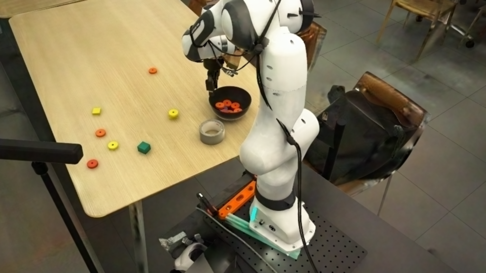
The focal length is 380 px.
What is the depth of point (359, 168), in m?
1.602
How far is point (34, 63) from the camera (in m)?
1.776
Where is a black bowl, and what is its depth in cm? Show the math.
Pixel: (238, 92)
Opposite edges: (209, 103), (251, 103)
Size in pixels = 251 − 209 = 42 px
Actual size ≈ 16.9 cm
Distance from the camera = focal length × actual size / size in pixels = 380 × 16.9 / 42 = 152.9 cm
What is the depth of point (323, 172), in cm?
144.1
